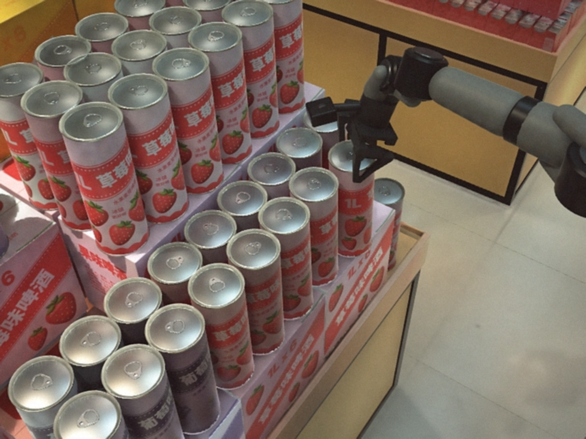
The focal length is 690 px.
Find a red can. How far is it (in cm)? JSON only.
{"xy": [105, 177], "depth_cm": 89.5}
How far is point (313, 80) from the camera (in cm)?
278.0
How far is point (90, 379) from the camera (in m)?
0.904
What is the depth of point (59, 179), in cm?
96.3
